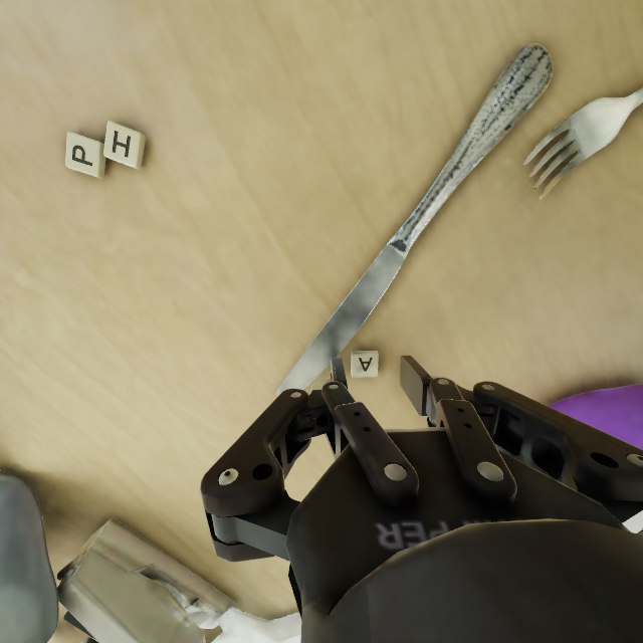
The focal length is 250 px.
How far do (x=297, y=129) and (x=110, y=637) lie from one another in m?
0.368

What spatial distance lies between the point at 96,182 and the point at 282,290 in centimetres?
12.8

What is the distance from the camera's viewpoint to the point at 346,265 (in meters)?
0.164

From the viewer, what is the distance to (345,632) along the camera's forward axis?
36mm

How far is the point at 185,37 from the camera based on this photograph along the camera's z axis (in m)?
0.134

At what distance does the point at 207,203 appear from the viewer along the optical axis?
0.505 ft

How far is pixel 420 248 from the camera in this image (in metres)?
0.162

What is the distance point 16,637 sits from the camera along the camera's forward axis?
18.1 cm

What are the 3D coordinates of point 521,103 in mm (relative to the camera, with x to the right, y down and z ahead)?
(110, -120, 137)

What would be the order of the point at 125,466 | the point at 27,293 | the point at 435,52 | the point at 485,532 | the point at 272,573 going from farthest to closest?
the point at 272,573 → the point at 125,466 → the point at 27,293 → the point at 435,52 → the point at 485,532

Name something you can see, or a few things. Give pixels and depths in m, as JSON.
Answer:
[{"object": "letter tile", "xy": [368, 369], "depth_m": 0.176}, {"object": "butter knife", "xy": [507, 100], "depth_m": 0.137}, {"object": "silver fork", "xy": [585, 128], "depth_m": 0.144}]

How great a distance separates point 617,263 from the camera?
0.542 ft

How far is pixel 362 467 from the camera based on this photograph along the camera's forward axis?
2.97 inches

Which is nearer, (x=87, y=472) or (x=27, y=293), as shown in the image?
(x=27, y=293)

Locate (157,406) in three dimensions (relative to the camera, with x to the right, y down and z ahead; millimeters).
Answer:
(-124, 64, 188)

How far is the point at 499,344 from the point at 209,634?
38.9 centimetres

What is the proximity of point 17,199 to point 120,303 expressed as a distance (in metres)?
0.082

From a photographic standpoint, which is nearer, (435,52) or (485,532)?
(485,532)
